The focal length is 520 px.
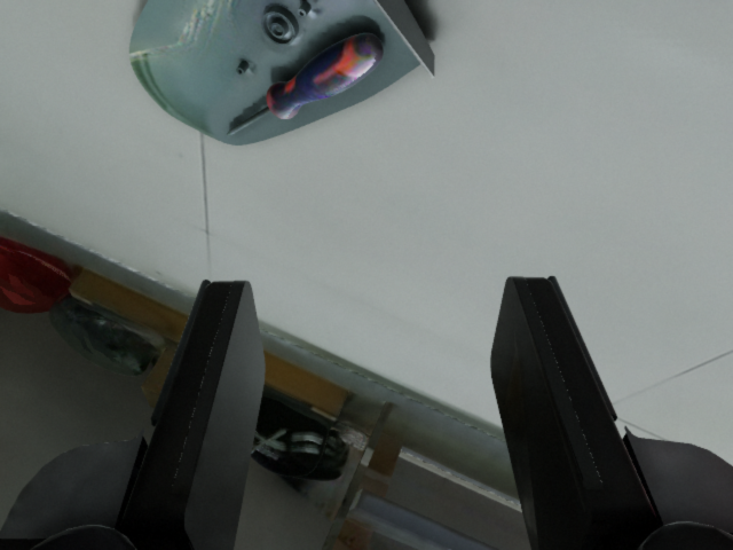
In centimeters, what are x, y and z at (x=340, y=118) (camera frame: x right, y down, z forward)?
(-2.4, -14.5, 47.8)

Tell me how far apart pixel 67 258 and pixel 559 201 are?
93.3 cm

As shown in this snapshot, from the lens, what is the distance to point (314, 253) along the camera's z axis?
2.211 ft

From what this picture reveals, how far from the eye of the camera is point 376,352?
835mm

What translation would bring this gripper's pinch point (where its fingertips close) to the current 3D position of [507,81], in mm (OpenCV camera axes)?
(105, -153, 306)

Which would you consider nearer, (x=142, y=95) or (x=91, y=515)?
(x=91, y=515)

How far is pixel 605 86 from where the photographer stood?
0.367 meters

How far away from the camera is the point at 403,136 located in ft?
1.537

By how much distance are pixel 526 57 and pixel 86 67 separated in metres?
0.455

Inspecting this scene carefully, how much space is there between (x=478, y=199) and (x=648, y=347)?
0.270 meters

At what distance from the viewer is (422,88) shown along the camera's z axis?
0.422m

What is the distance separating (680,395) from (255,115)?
584 mm

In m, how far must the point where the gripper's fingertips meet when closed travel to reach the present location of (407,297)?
0.593

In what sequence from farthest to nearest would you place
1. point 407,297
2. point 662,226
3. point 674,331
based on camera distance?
1. point 407,297
2. point 674,331
3. point 662,226

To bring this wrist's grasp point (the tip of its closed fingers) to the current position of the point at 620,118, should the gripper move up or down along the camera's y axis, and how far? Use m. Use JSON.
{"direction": "up", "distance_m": 0.122}

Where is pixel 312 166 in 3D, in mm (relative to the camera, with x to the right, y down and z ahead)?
(-57, -114, 544)

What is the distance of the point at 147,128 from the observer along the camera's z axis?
23.46 inches

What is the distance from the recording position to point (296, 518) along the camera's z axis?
1.124m

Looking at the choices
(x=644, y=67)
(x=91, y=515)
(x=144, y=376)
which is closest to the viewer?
(x=91, y=515)

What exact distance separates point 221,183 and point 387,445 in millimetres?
727

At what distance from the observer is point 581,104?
0.384 meters

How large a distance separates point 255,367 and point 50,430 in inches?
50.11

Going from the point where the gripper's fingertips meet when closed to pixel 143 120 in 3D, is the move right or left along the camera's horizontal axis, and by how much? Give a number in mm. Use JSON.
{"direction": "left", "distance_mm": 254}

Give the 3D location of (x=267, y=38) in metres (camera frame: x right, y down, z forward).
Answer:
(-0.083, -0.199, 0.436)

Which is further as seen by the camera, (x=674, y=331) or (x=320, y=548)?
(x=320, y=548)

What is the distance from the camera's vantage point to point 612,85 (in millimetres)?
364

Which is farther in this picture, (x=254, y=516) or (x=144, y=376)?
(x=144, y=376)
